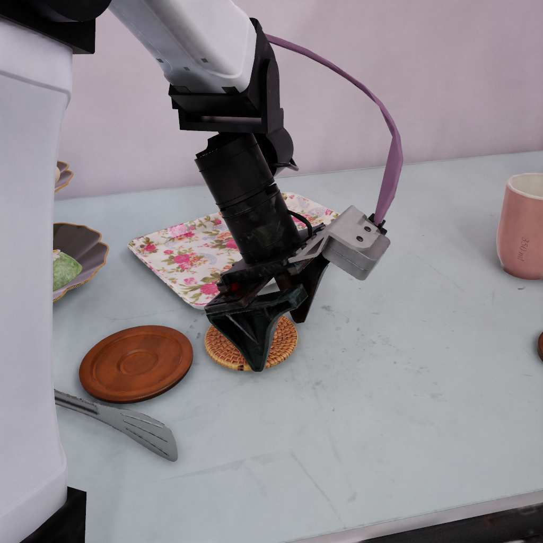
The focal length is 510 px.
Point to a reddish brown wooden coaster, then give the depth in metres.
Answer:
(154, 356), 0.533 metres

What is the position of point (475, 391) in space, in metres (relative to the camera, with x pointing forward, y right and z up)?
(0.479, 0.191, -0.112)

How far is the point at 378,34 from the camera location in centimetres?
88.6

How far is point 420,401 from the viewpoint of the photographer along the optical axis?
1.544ft

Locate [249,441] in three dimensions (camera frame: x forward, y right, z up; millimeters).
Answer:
(438, -19, -145)

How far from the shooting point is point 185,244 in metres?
0.75

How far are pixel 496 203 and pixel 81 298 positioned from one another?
0.65 metres

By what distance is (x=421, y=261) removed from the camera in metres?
0.69

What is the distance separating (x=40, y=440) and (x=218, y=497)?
8.35 inches

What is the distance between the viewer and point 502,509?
0.39 meters

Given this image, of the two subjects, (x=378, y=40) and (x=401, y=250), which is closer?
(x=401, y=250)

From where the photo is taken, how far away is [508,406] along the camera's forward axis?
461 millimetres

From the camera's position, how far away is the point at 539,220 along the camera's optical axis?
1.920 ft

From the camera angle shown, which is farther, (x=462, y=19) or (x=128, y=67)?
(x=462, y=19)

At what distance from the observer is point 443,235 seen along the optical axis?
750 mm

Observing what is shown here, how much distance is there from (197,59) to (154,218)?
0.52 metres

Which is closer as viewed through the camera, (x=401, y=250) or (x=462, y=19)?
(x=401, y=250)

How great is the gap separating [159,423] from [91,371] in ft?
0.47
